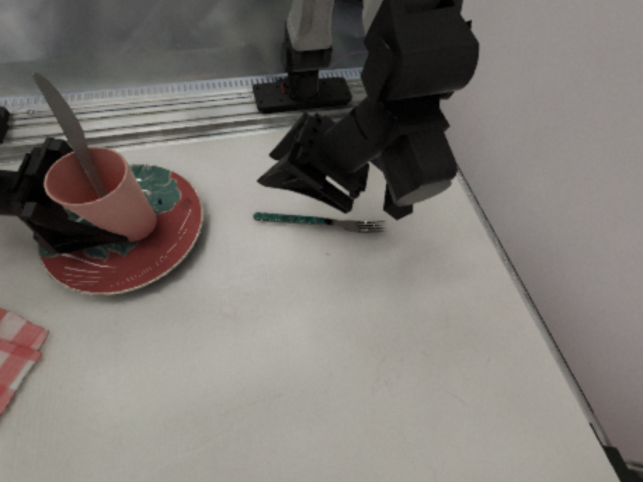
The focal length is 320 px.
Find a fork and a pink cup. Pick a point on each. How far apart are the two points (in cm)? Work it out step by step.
Fork: pixel (270, 217), depth ≈ 53.2 cm
Pink cup: pixel (107, 212), depth ≈ 39.6 cm
Difference across the image ≈ 16.6 cm
Depth difference = 53.2 − 39.6 = 13.6 cm
Distance = √(difference across the image² + depth difference²) = √(16.6² + 13.6²) = 21.5 cm
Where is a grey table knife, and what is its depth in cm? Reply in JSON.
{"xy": [66, 115], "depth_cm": 37.1}
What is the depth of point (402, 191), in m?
0.293
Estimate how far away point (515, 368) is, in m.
0.479
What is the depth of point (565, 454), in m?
0.434
